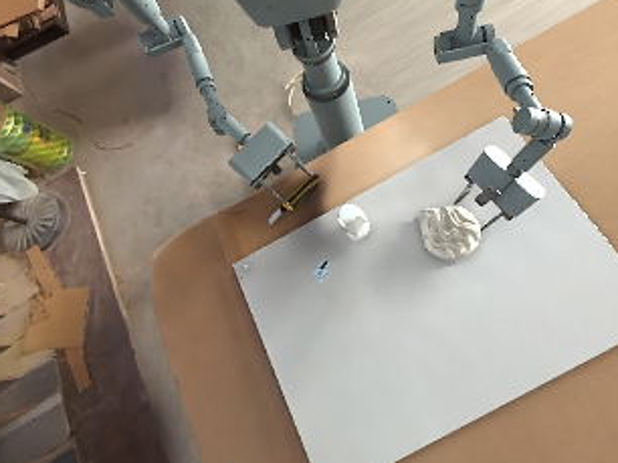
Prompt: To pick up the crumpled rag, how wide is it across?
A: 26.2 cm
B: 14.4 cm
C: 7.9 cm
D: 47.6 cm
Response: B: 14.4 cm

